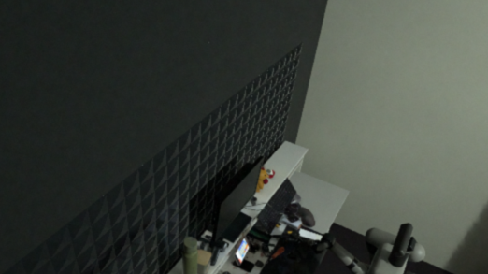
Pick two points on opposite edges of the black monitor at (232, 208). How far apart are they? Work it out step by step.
True span ≈ 40.3 cm
Endpoints: (225, 239), (243, 165)
Apparent span = sqrt((243 - 225)^2 + (239 - 165)^2) = 76 px
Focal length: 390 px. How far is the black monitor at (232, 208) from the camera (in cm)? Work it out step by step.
Distance = focal length * true span / apparent span = 390 * 40.3 / 76 = 206.8 cm
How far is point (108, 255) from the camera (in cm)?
146.5
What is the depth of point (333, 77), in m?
2.855
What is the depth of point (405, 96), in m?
2.650
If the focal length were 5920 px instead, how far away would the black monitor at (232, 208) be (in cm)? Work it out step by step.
Distance = focal length * true span / apparent span = 5920 * 40.3 / 76 = 3139.2 cm
